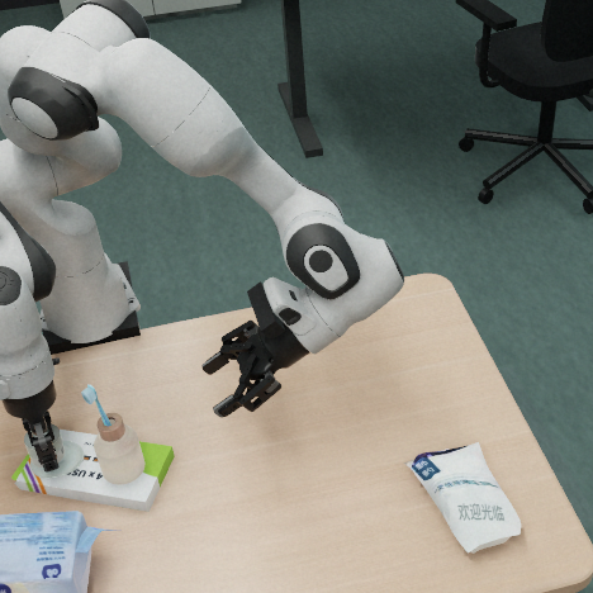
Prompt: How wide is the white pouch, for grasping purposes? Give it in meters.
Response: Around 0.10m

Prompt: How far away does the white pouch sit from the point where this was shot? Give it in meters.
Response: Around 1.28m

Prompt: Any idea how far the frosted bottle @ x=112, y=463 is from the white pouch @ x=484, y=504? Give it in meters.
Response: Around 0.55m

